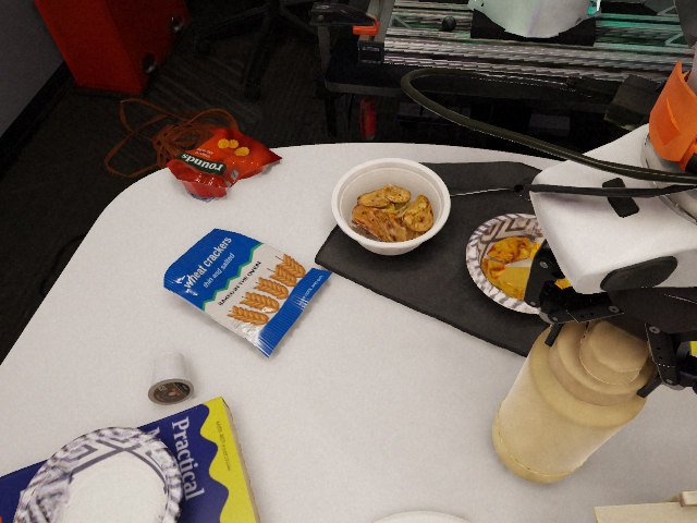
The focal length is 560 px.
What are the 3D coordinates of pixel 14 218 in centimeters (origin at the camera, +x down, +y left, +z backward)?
(-14.1, 109.3, -181.7)

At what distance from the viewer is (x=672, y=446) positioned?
59.3 centimetres

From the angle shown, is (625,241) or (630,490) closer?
(625,241)

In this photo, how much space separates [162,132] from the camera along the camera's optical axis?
198.4 cm

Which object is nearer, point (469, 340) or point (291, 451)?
point (291, 451)

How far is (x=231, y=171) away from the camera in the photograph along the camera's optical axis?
82.8cm

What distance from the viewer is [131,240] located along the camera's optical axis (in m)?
0.79

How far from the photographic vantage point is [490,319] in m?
0.69

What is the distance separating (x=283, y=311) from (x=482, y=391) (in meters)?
0.25

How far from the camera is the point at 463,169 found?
82.1cm

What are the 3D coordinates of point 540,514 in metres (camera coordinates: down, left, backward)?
(0.255, -0.194, -0.560)

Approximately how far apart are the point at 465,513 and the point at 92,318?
0.51 metres

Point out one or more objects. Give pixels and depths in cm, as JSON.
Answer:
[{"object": "chip", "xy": [515, 250], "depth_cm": 73.3}, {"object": "blue snack bag", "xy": [221, 264], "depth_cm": 72.2}, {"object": "red snack bag", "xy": [211, 180], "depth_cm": 79.2}, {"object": "small white coffee pod", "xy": [178, 381], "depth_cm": 61.6}, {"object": "chair", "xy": [249, 93], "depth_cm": 206.9}, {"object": "tan water bottle", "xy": [524, 432], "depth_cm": 49.7}]

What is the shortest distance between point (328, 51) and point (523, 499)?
0.68 m

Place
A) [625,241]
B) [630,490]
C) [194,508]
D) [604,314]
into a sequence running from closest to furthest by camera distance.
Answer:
[625,241]
[604,314]
[194,508]
[630,490]

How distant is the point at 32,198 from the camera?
1865 millimetres

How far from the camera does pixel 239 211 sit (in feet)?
2.66

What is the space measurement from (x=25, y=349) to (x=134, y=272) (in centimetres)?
15.9
